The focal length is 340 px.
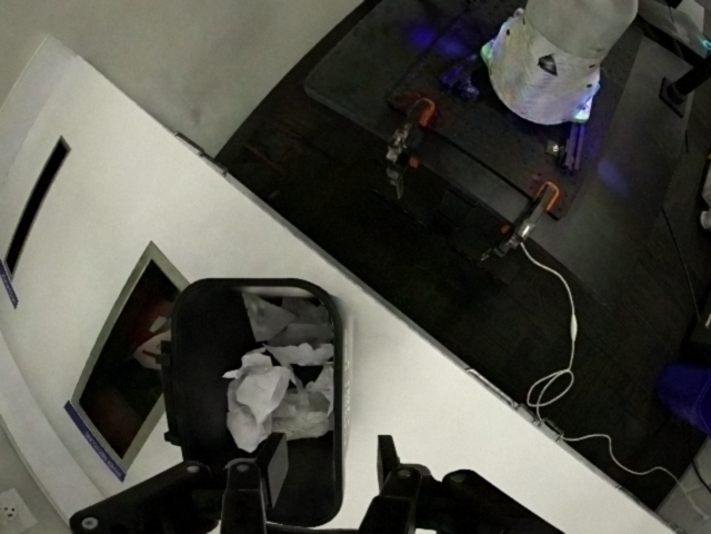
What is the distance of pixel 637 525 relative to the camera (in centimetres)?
29.7

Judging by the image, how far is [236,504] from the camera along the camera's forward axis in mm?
77

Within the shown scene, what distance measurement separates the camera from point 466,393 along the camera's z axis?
355mm

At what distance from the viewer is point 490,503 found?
0.269 ft

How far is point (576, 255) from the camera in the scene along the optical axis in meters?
0.421

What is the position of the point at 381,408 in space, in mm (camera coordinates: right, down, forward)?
(29, 160, 366)

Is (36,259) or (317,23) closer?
(36,259)

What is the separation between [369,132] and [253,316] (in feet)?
3.717

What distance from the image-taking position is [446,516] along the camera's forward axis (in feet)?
0.309

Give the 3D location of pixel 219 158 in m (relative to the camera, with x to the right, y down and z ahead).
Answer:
(-0.545, -0.434, 1.260)

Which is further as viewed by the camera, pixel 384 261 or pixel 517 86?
pixel 384 261

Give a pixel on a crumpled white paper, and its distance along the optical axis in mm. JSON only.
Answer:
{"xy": [286, 358], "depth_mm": 312}

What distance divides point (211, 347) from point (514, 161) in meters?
0.436

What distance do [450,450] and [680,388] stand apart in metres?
1.308

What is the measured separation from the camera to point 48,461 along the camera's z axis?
14.55 inches

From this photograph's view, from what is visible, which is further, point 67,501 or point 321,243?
point 321,243

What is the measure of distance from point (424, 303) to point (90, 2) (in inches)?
52.45

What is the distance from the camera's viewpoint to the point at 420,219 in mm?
1134
